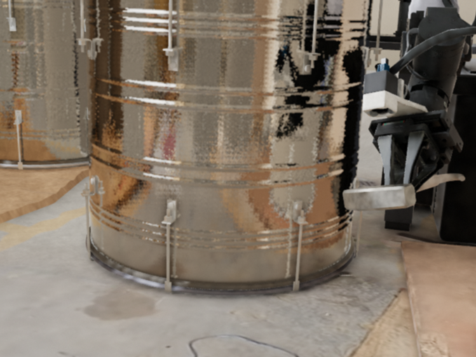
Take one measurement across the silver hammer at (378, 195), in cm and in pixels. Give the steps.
True size ≈ 2.8 cm
Edges: (378, 185), (380, 210)
Size in the image = √((380 - 378)² + (210 - 185)²) = 25 px
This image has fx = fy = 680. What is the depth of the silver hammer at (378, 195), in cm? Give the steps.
Depth = focal length · true size / size in the image = 680 · 2.8 / 25 = 76.2 cm
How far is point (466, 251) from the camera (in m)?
1.156
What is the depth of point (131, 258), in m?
1.017
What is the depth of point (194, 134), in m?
0.922
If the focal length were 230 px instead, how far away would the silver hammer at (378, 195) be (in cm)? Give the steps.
Depth = focal length · true size / size in the image = 230 · 2.8 / 25 = 25.8 cm
